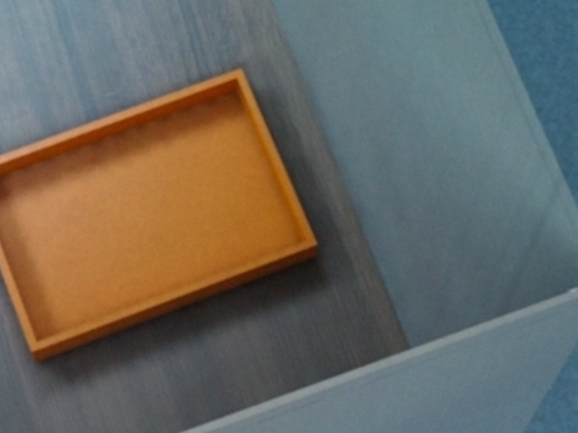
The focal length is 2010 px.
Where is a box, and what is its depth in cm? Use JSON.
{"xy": [87, 225], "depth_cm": 207.6}
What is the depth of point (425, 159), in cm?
168.8
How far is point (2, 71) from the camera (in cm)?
214.1
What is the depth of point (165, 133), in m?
2.112
